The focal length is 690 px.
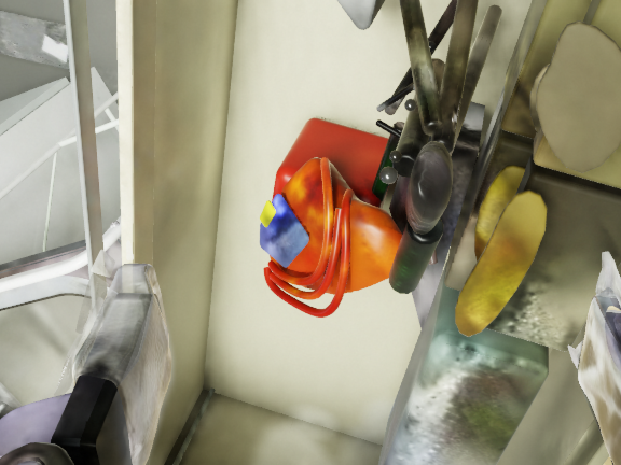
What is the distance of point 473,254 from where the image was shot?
1.474ft

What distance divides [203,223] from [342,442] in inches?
12.11

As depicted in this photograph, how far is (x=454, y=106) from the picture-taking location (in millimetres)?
288

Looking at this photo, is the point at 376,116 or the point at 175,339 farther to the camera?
the point at 175,339

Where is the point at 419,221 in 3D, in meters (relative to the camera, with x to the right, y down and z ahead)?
(0.045, -0.005, 0.278)

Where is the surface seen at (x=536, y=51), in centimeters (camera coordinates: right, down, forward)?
(12.1, -9.7, 36.1)

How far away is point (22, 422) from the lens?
112mm

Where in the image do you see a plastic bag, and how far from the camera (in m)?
[0, 31], 1.834 m

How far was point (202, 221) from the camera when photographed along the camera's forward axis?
557mm

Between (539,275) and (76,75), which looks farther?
(539,275)

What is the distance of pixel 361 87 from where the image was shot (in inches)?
19.46

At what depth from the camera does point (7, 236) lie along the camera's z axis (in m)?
1.48

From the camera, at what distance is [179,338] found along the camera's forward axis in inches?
23.45

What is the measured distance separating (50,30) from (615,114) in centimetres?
173.3

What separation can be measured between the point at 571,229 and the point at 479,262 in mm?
56

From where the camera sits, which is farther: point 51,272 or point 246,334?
point 51,272

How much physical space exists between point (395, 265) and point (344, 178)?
123mm

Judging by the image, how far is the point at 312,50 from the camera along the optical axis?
0.49 metres
